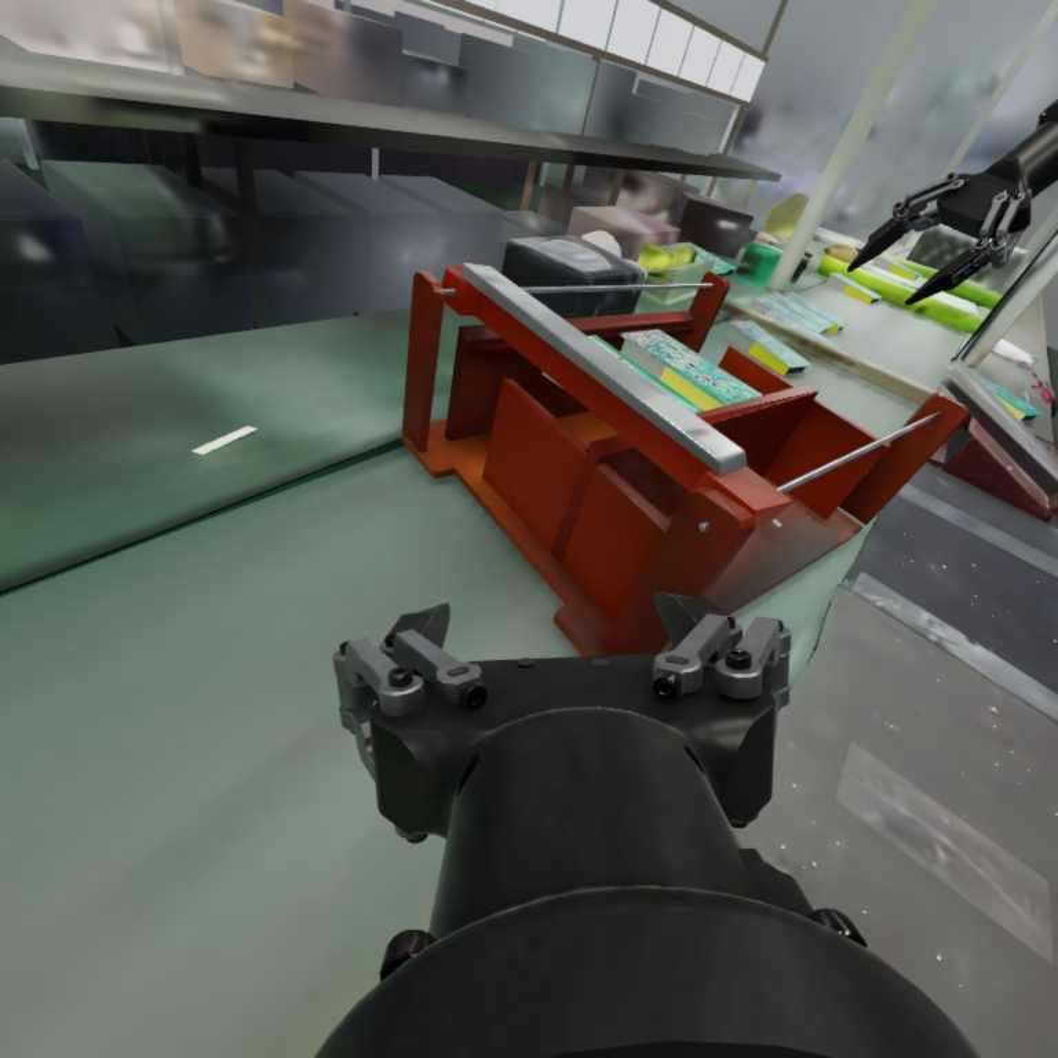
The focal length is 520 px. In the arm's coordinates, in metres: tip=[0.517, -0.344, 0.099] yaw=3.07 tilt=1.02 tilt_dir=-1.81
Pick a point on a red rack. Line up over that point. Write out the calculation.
Red rack: pixel (557, 460)
Going straight down, the gripper lands at: (491, 749)
Gap right in the image: about 0.031 m
Gap up in the image: about 0.189 m
Image right, in the arm's axes = (cos(yaw), sin(yaw)) = (cos(3.07), sin(3.07)) = (-0.997, 0.072)
Image up, in the arm's axes = (-sin(yaw), cos(yaw)) = (-0.072, -0.997)
Move = gap right * image right + gap up * image up = 0.031 * (-0.997, 0.072) + 0.189 * (-0.072, -0.997) = (-0.045, -0.186) m
Goal = tip + move = (0.517, -0.344) + (-0.045, -0.186) = (0.472, -0.530) m
Length of the move = sqrt((-0.045)^2 + (-0.186)^2) = 0.191 m
Already lined up (within 0.02 m)? 0.191 >= 0.02, so no
